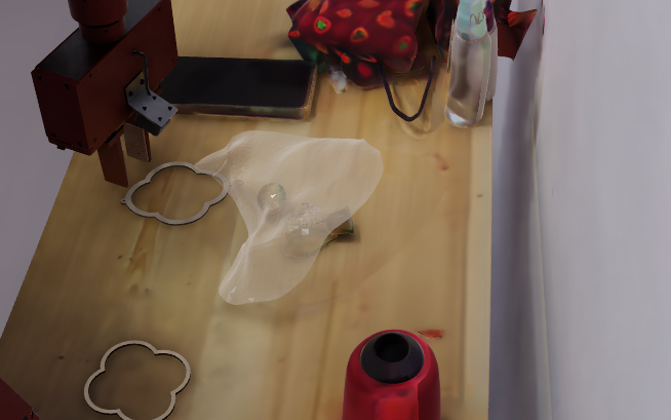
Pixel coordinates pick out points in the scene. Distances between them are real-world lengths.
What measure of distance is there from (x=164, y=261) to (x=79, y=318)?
0.091 meters

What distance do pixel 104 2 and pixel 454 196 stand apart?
35.9 cm

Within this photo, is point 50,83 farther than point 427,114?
No

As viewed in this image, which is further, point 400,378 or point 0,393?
point 400,378

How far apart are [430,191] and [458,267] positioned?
0.325 ft

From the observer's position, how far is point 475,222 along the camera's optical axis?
1.006 meters

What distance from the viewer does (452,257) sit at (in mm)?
974

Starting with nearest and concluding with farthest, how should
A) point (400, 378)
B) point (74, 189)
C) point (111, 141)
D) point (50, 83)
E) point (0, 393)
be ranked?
1. point (0, 393)
2. point (400, 378)
3. point (50, 83)
4. point (111, 141)
5. point (74, 189)

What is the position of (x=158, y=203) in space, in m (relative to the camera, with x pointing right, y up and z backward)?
(-0.162, 0.006, -1.025)

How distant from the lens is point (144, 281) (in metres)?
0.955

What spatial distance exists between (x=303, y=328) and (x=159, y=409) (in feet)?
0.446

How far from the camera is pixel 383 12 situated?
112.4 cm

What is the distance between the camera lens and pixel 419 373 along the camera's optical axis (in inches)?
30.36

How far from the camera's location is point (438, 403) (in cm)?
79.9

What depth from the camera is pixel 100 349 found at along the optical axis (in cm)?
90.1

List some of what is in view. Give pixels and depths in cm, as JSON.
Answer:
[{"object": "red patterned cloth", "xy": [357, 24], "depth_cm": 112.6}, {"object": "clear bottle", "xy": [472, 84], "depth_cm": 106.6}, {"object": "translucent plastic bag", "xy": [259, 175], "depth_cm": 98.7}]

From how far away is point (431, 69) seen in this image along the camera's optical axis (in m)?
1.155

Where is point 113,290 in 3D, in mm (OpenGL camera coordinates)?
(-188, -68, -948)
